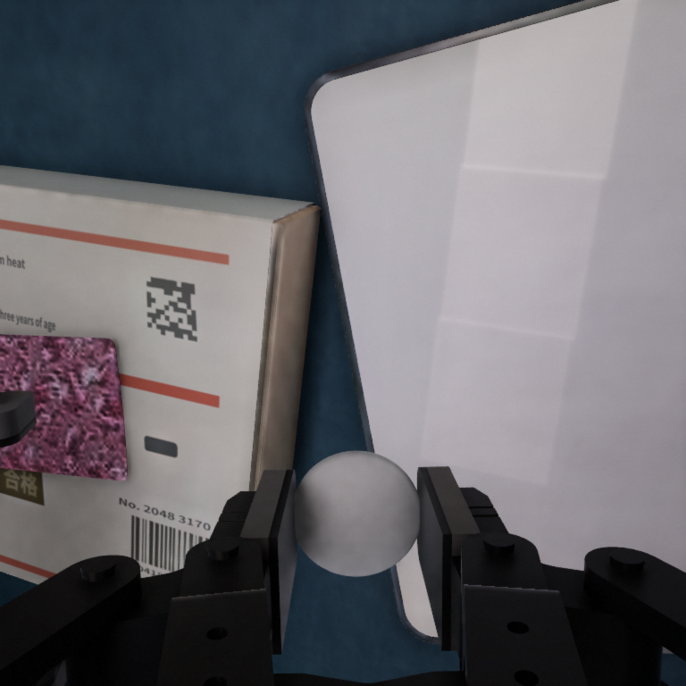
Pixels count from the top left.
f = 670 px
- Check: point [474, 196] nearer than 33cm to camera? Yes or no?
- Yes
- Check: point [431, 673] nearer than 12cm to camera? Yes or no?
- Yes
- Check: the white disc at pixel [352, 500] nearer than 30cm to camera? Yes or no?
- Yes
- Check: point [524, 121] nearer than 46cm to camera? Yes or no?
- Yes
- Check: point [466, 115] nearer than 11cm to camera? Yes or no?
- No
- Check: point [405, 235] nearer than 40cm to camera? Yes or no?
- Yes
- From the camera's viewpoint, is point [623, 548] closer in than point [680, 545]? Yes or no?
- Yes
